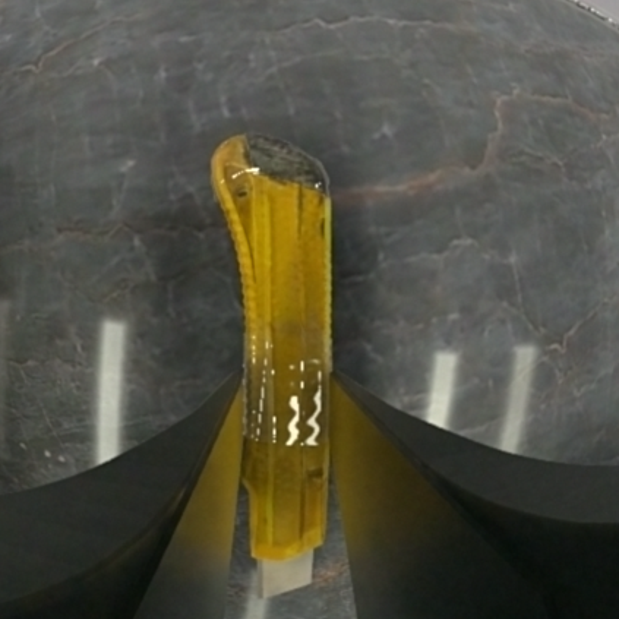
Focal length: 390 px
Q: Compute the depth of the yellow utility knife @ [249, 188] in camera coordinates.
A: approx. 9.7 cm
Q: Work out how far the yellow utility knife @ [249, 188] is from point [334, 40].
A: approx. 10.2 cm
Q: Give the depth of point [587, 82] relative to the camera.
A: approx. 16.1 cm
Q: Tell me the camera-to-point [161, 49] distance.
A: approx. 13.3 cm
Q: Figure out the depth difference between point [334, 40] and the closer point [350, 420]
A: approx. 6.2 cm
